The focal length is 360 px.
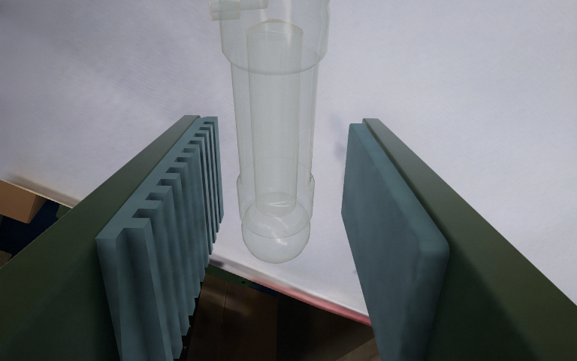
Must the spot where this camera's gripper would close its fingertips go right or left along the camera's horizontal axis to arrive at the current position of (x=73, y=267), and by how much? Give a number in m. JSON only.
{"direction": "left", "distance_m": 0.017}

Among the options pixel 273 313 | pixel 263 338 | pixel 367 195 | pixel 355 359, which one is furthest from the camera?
pixel 273 313

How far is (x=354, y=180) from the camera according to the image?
7.1cm

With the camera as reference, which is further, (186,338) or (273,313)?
(273,313)

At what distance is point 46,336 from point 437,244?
0.035 m

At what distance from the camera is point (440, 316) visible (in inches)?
1.51

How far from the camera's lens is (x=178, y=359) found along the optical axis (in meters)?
0.623

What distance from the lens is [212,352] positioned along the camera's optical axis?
118.1 centimetres

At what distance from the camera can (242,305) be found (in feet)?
4.492

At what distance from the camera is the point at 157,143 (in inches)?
2.38

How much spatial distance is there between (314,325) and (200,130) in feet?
2.511

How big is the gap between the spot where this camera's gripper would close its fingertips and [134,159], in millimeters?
35

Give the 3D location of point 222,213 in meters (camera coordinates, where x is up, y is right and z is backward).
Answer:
(-0.008, -0.016, -0.084)

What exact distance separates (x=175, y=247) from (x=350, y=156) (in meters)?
0.041

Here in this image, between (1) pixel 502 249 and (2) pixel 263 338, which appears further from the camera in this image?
(2) pixel 263 338

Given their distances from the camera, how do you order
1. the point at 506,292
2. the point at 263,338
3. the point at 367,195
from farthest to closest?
the point at 263,338
the point at 367,195
the point at 506,292

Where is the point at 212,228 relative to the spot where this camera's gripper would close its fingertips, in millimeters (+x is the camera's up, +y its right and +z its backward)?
(-12, -14, 7)

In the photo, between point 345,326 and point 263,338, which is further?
point 263,338

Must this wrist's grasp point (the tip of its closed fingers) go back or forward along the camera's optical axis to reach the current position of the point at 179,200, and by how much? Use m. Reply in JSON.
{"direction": "back", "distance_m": 0.032}

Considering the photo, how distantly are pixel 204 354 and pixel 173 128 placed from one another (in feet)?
4.127

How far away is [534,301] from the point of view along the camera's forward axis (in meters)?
0.028

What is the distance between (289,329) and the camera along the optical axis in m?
0.837

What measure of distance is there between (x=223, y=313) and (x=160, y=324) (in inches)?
53.49

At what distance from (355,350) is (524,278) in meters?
0.673

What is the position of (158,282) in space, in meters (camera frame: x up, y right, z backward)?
(-0.012, -0.015, -0.042)

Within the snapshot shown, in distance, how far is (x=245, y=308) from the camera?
1.368 m

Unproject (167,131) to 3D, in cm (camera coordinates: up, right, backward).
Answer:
(0.9, -2.2, -6.6)
